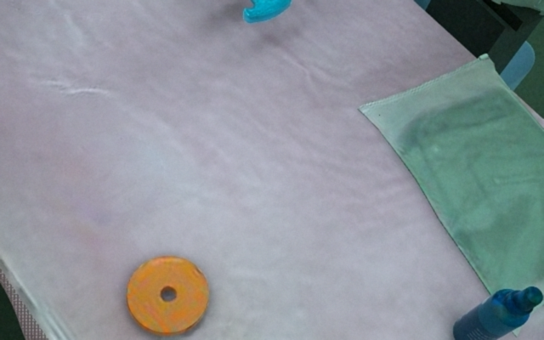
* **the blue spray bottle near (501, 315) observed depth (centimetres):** 65
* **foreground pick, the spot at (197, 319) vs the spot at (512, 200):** spot at (197, 319)
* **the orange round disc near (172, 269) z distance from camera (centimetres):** 71
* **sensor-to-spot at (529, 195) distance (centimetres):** 85
